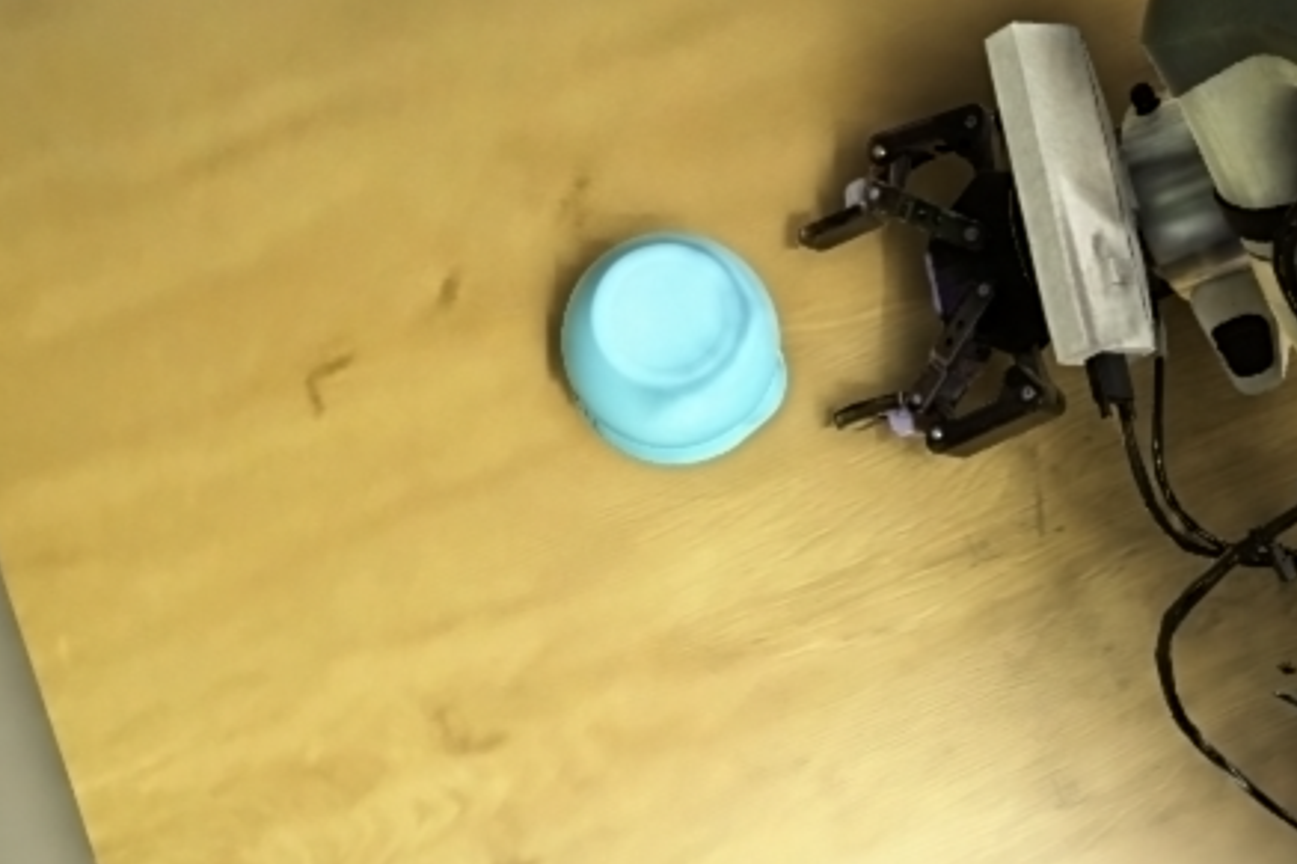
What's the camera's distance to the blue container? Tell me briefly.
Around 0.864 m.
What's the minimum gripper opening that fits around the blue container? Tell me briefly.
Approximately 0.098 m.
